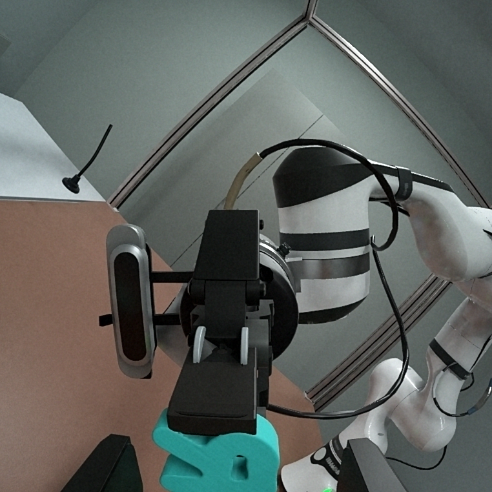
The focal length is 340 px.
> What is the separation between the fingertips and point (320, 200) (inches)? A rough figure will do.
10
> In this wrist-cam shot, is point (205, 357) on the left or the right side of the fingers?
left
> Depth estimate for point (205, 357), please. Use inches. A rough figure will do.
4
